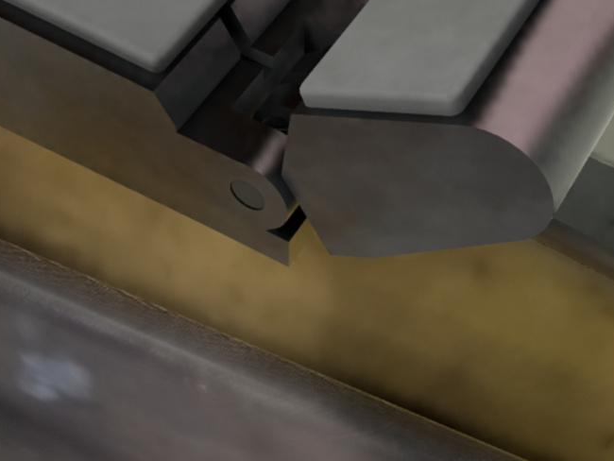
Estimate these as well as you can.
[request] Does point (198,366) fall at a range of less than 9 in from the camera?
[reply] No
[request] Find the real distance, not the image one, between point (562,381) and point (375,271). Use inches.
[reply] Roughly 2.4 in
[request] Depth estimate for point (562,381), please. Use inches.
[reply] Roughly 12.3 in
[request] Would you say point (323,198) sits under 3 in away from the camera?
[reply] No
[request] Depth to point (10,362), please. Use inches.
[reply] Roughly 13.8 in
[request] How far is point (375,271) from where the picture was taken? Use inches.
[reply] Roughly 12.6 in
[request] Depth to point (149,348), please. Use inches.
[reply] Roughly 13.0 in
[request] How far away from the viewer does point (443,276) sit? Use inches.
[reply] Roughly 12.4 in
